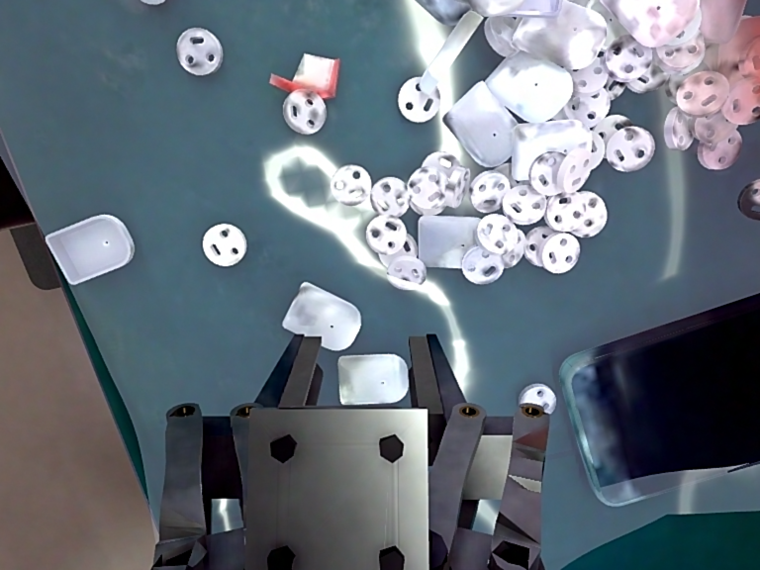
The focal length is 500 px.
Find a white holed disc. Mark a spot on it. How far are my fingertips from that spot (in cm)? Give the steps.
Where the fingertips would meet: pixel (365, 355), depth ≈ 21.7 cm
White holed disc: pixel (183, 47), depth ≈ 20.0 cm
Ahead = object depth - fingertip depth = 20.0 - 21.7 = -1.7 cm
Right of the fingertips ≈ -7.3 cm
Down from the fingertips ≈ -12.6 cm
Total distance = √(ahead² + right² + down²) = √((-1.7)² + (-7.3)² + (-12.6)²) = 14.7 cm
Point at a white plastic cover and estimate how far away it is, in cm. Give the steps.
Position in the image: (439, 245)
Opposite edges: (449, 215), (449, 268)
Apparent size = 268 - 215 = 53 px
True size ≈ 2.3 cm
Distance from the camera = focal length × true size / apparent size = 500 × 2.3 / 53 = 21.7 cm
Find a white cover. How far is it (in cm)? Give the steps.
Position in the image: (368, 378)
Opposite edges: (372, 355), (374, 403)
Apparent size = √((374 - 372)² + (403 - 355)²) = 48 px
True size ≈ 2.2 cm
Distance from the camera = focal length × true size / apparent size = 500 × 2.2 / 48 = 22.9 cm
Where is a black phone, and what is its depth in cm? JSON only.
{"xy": [624, 415], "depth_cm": 23.5}
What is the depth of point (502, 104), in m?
0.203
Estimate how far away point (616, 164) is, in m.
0.205
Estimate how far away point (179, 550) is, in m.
0.098
